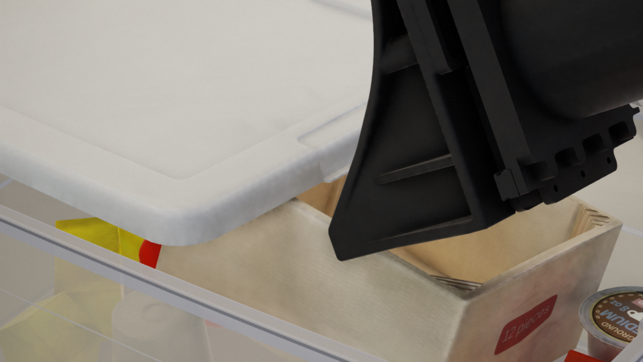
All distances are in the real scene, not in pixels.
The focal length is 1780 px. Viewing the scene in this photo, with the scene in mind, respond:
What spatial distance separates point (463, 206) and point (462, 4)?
73 mm

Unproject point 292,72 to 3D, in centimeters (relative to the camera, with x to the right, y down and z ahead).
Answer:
(-1.2, -4.5, 73.7)

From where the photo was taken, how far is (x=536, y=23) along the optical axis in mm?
553

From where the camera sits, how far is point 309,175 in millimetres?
666

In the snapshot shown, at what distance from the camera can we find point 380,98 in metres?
0.593

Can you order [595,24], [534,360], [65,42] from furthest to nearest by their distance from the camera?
1. [65,42]
2. [534,360]
3. [595,24]

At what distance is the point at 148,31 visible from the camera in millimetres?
781

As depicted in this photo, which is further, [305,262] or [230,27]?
[230,27]

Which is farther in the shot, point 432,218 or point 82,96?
point 82,96

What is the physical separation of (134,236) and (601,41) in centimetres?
33.8

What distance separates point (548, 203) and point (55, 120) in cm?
22.8

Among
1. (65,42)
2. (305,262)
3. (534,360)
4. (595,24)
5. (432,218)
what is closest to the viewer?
(595,24)

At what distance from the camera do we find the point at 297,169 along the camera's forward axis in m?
0.661

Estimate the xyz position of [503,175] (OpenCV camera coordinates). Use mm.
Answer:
(57, -2, 562)

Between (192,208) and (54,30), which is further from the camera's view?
(54,30)

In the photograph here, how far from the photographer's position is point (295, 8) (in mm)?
796

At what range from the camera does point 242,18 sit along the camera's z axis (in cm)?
78.9

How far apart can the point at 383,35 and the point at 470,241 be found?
21.1 cm

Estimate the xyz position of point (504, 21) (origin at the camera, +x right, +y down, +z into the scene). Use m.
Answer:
(0.057, -0.050, 0.560)

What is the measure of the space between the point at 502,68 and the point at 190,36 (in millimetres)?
249

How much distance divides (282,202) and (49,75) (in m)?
0.142

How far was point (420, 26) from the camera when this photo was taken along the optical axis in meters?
0.564

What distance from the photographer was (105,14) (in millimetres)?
799
